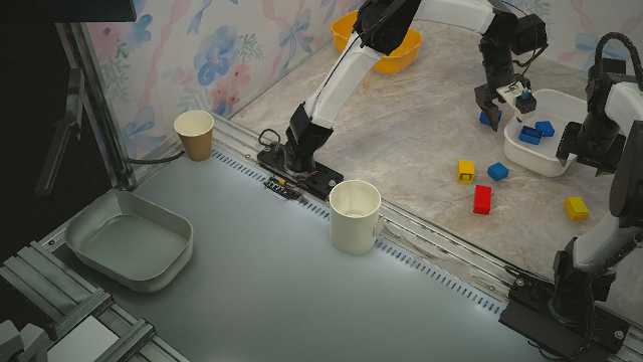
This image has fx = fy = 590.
<question>Camera distance of the tub at column 145, row 231? Report lengths in m. Number only.</question>
<answer>1.21</answer>
<question>I want to know how far the tub at column 145, row 231 is from the blue toy brick at column 532, row 135. Report lengths in m. Number only.</question>
<answer>0.90</answer>
<question>I'm wondering how far the paper cup at column 191, row 126 is from the spot at pixel column 189, row 153. Report lengths in m. Number only.</question>
<answer>0.07</answer>
<question>How far are the yellow toy brick at column 463, row 174 and the red toy brick at column 481, row 193 from each other? Report lengths in m. Number only.</question>
<answer>0.07</answer>
